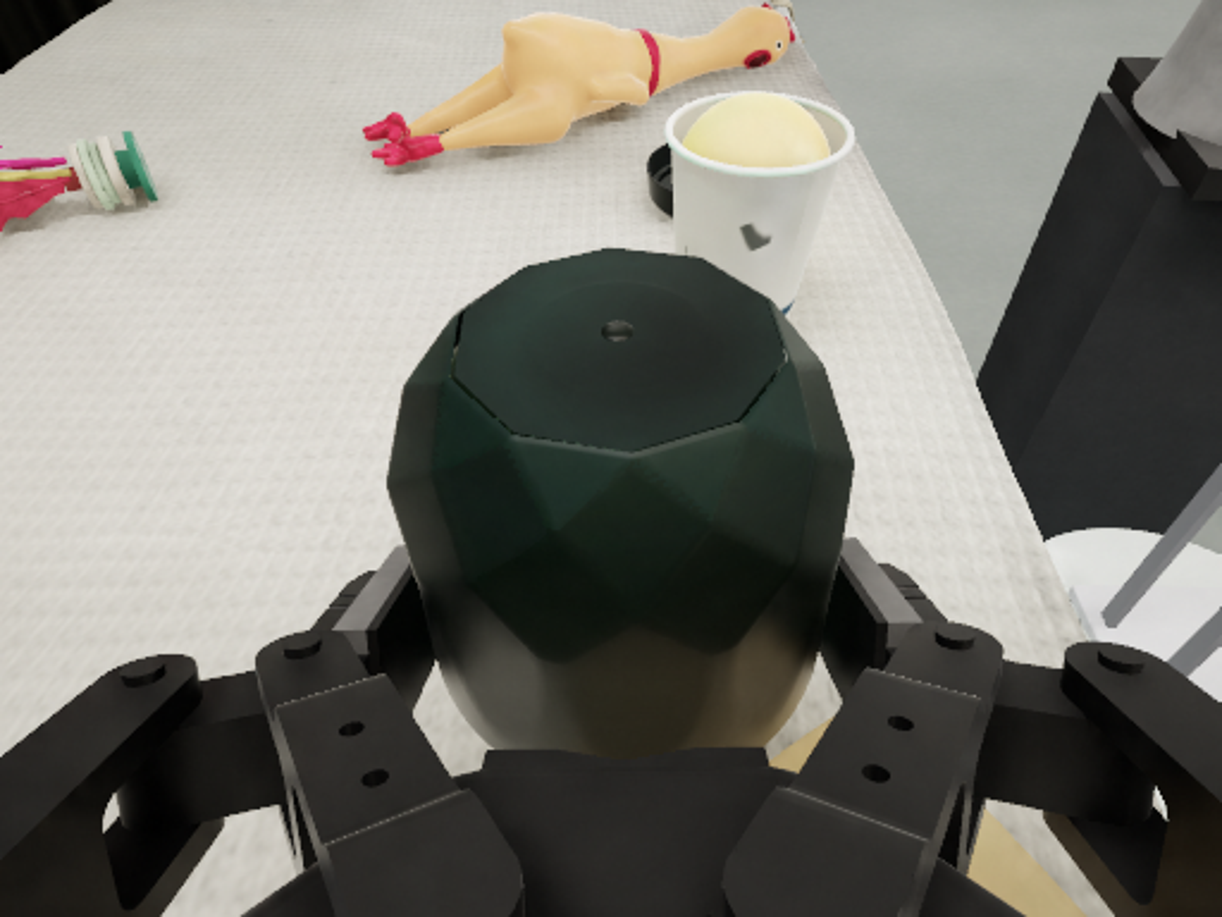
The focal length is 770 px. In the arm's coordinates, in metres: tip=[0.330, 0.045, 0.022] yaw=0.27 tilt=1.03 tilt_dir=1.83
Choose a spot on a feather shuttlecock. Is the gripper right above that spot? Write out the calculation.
Feather shuttlecock: pixel (101, 187)
Where the gripper would land: (627, 768)
Offset right in the image ~ -0.286 m
Offset up in the image ~ 0.314 m
Image right, in the arm's axes = (cos(yaw), sin(yaw)) = (cos(0.27), sin(0.27)) = (0.964, 0.267)
Image up, in the arm's axes = (-sin(yaw), cos(yaw)) = (-0.267, 0.964)
Move = offset right * image right + offset up * image up = -0.286 * (0.964, 0.267) + 0.314 * (-0.267, 0.964) = (-0.360, 0.226) m
Target = tip + move = (0.330, 0.045) + (-0.360, 0.226) = (-0.030, 0.271) m
Length of the move = sqrt((-0.360)**2 + 0.226**2) = 0.425 m
Lined up (within 0.02 m)? 0.425 >= 0.02, so no
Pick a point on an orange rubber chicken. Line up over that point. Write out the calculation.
Orange rubber chicken: pixel (533, 82)
Where the gripper would land: (627, 768)
Offset right in the image ~ -0.053 m
Offset up in the image ~ 0.411 m
Image right, in the arm's axes = (cos(yaw), sin(yaw)) = (cos(0.27), sin(0.27)) = (0.964, 0.267)
Image up, in the arm's axes = (-sin(yaw), cos(yaw)) = (-0.267, 0.964)
Move = offset right * image right + offset up * image up = -0.053 * (0.964, 0.267) + 0.411 * (-0.267, 0.964) = (-0.161, 0.382) m
Target = tip + move = (0.330, 0.045) + (-0.161, 0.382) = (0.169, 0.427) m
Length of the move = sqrt((-0.161)**2 + 0.382**2) = 0.415 m
Lined up before moving (within 0.02 m)? 0.415 >= 0.02, so no
